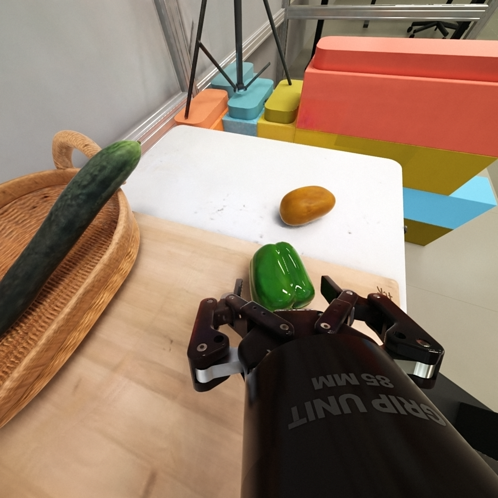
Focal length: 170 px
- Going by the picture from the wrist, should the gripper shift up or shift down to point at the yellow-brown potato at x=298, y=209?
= up
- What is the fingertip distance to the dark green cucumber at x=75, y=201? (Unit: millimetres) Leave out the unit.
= 263
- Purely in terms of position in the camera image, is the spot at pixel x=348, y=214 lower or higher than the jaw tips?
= Higher.
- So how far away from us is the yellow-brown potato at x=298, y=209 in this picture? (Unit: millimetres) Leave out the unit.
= 274
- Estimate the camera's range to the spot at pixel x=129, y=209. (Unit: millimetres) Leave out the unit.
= 231
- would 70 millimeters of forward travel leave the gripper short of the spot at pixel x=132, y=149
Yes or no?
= No.
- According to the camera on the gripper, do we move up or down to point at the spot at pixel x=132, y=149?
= up
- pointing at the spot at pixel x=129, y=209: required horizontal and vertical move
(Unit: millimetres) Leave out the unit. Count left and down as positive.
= [202, -83]
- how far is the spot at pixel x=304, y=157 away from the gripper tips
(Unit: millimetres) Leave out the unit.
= 336
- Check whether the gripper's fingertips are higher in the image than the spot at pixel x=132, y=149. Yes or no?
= No.
